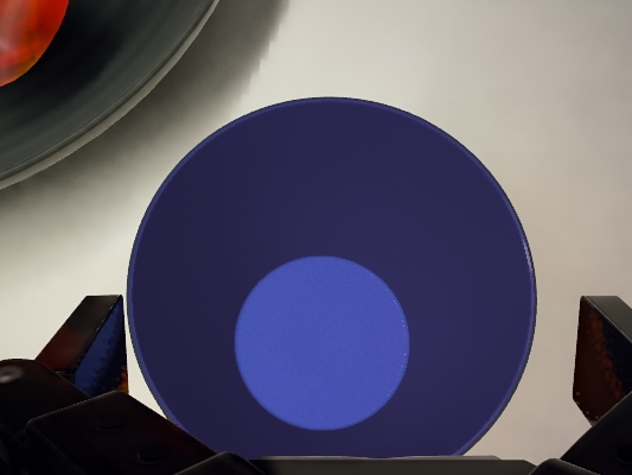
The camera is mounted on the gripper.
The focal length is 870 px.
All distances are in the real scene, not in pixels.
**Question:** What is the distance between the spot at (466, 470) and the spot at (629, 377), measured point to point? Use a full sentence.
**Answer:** The spot at (466, 470) and the spot at (629, 377) sit about 5.1 cm from each other.

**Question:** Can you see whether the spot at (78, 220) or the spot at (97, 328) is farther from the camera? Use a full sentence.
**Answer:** Between the spot at (78, 220) and the spot at (97, 328), the one lying at greater depth is the spot at (78, 220).

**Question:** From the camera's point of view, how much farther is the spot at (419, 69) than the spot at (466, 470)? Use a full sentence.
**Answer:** Relative to the camera, the spot at (419, 69) is deeper than the spot at (466, 470) by 18.3 cm.

